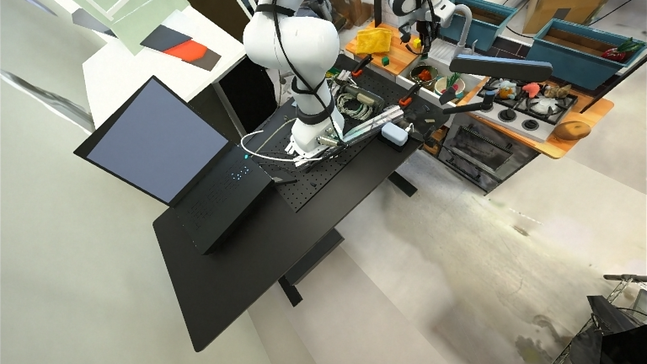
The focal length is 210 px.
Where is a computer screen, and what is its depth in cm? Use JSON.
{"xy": [195, 152], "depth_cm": 82.6}
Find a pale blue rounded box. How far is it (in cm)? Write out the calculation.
Pixel: (387, 132)
Opposite edges: (383, 126), (405, 140)
Apparent size = sqrt((405 - 383)**2 + (140 - 126)**2) = 26 px
True size ~ 9.2 cm
Distance from the camera = focal length * true size / apparent size = 210 * 9.2 / 26 = 74.3 cm
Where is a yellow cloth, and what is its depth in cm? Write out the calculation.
Pixel: (365, 38)
Opposite edges: (357, 41), (390, 41)
Apparent size = 390 - 357 = 33 px
True size ~ 18.9 cm
Distance from the camera = focal length * true size / apparent size = 210 * 18.9 / 33 = 120.3 cm
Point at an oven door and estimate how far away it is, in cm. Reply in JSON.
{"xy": [453, 163], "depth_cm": 125.5}
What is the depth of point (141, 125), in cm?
73.3
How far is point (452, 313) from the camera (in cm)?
111.1
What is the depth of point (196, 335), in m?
0.72
